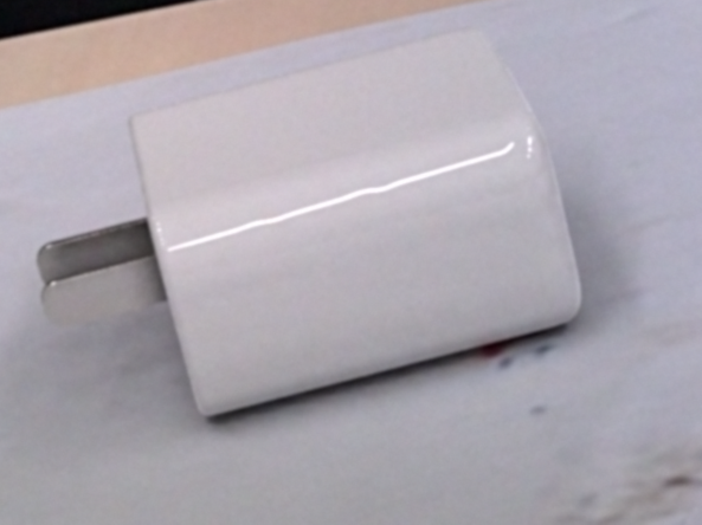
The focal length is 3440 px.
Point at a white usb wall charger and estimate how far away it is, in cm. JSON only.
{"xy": [385, 172], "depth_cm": 40.9}
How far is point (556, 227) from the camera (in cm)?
41.0
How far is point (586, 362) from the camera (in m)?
0.41
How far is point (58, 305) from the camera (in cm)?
42.7
